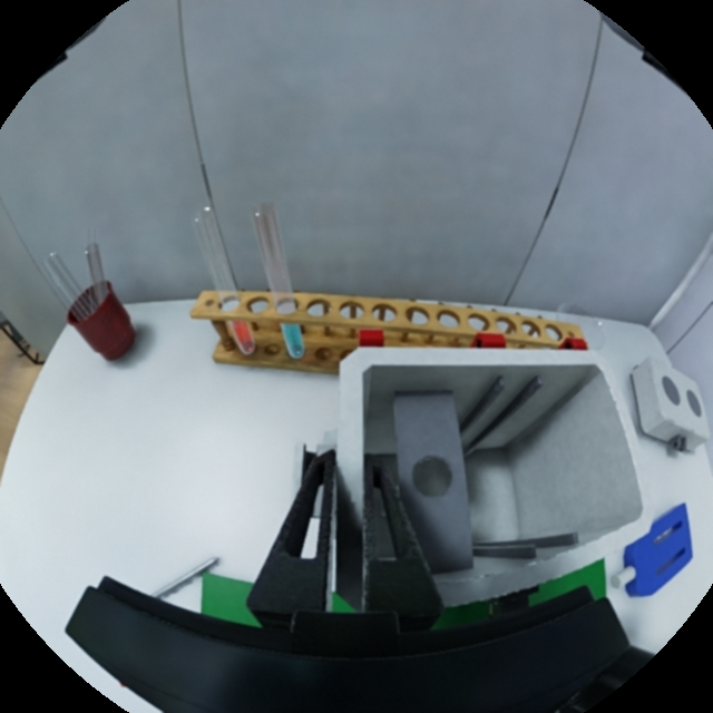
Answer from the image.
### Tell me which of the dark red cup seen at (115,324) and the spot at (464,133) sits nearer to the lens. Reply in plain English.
The spot at (464,133), I think.

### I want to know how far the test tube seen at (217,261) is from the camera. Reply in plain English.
Looks like 0.204 meters.

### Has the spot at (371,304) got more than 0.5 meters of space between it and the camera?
no

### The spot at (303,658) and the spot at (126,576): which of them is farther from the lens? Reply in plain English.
The more distant is the spot at (126,576).

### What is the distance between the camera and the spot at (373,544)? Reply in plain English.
It's about 0.064 meters away.

